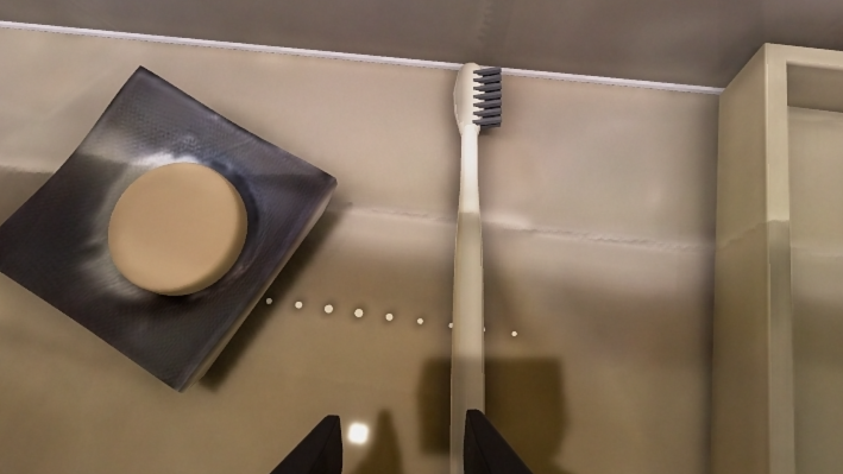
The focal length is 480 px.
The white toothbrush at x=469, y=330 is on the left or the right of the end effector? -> right
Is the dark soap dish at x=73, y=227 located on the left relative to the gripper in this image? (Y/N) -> Y.
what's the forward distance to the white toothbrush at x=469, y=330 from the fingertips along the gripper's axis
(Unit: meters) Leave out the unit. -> 0.057
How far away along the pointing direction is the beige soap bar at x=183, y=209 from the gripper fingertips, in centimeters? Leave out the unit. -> 7.3
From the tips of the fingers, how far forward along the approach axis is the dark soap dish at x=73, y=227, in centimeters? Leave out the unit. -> 7.5
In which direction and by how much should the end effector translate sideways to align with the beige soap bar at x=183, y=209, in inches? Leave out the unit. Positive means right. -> -3.0
